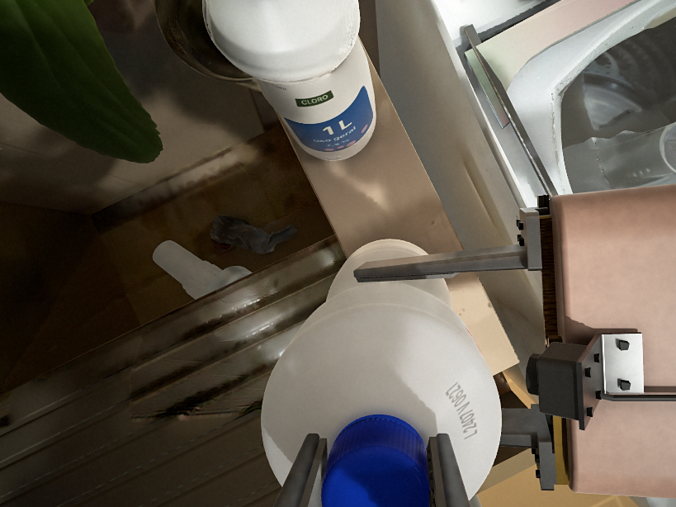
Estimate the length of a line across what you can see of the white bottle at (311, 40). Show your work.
Real size: about 6.1 cm
Edges: (252, 76), (359, 13)
Size in pixels = sqrt((359 - 252)^2 + (76 - 13)^2) = 124 px
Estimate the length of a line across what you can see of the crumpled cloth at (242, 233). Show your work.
Real size: about 12.8 cm
Edges: (212, 229), (284, 240)
Size in pixels = sqrt((284 - 212)^2 + (240 - 229)^2) = 73 px
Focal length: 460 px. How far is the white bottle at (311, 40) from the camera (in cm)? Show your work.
Distance = focal length * real size / size in pixels = 460 * 6.1 / 124 = 22.6 cm
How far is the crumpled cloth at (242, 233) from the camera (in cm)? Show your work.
Distance = focal length * real size / size in pixels = 460 * 12.8 / 73 = 80.7 cm
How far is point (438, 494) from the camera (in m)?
0.115
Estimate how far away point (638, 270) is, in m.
0.199
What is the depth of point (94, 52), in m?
0.151
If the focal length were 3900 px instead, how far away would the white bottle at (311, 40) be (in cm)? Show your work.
Distance = focal length * real size / size in pixels = 3900 * 6.1 / 124 = 191.9 cm
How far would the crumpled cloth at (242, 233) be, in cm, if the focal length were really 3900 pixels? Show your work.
Distance = focal length * real size / size in pixels = 3900 * 12.8 / 73 = 683.8 cm
